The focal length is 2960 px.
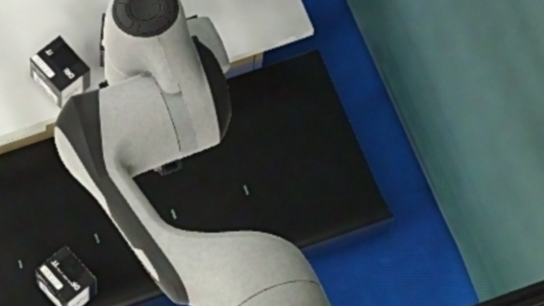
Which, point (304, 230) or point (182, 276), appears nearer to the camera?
point (182, 276)

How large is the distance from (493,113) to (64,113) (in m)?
0.607

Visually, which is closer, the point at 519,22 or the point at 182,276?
the point at 182,276

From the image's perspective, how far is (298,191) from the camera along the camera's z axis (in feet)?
11.894

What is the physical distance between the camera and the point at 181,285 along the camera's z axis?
9.611 ft

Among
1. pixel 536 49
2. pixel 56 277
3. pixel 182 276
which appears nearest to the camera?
pixel 182 276

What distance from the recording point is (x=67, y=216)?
3.597 metres

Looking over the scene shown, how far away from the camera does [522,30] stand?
125.46 inches

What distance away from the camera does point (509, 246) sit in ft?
11.570

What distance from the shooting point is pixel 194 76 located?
301.8 cm

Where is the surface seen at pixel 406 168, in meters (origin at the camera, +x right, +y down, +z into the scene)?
(0.169, 0.019, 3.730)

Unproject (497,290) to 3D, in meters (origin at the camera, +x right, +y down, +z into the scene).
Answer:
(0.275, 0.168, 3.611)

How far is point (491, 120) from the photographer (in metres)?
3.429

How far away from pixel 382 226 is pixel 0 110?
19.68 inches

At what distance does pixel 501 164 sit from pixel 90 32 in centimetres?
52.7

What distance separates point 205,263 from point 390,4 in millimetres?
856

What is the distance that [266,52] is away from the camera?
377.7 cm
